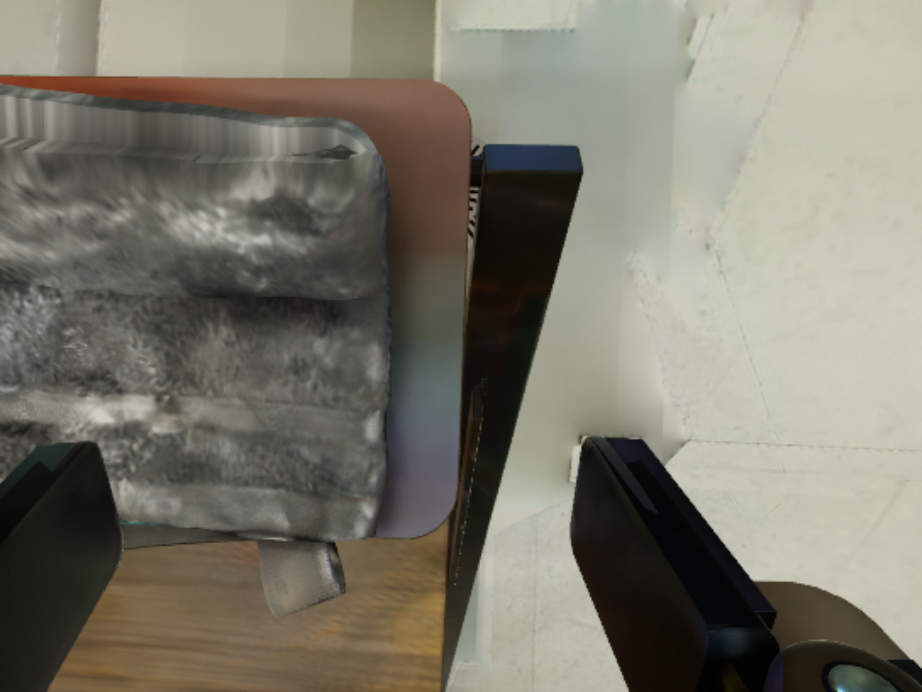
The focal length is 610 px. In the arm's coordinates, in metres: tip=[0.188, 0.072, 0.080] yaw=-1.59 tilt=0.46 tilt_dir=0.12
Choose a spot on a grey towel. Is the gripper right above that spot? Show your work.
Grey towel: pixel (275, 390)
Going straight down, the gripper lands at: (391, 422)
Offset right in the picture ~ -0.033 m
Offset up in the picture ~ 0.010 m
Picture right, in the arm's axes = (cos(yaw), sin(yaw)) = (cos(-1.59), sin(-1.59)) = (-0.019, -1.000)
Picture up, in the arm's axes = (-sin(yaw), cos(yaw)) = (1.000, -0.019)
Move = offset right * picture right + offset up * picture up = -0.033 * (-0.019, -1.000) + 0.010 * (1.000, -0.019) = (0.011, 0.033) m
Goal = tip + move = (0.188, 0.072) + (0.011, 0.033) = (0.199, 0.105) m
Distance to move = sqrt(0.011**2 + 0.033**2) = 0.035 m
Lined up (within 0.02 m)? 0.035 >= 0.02, so no
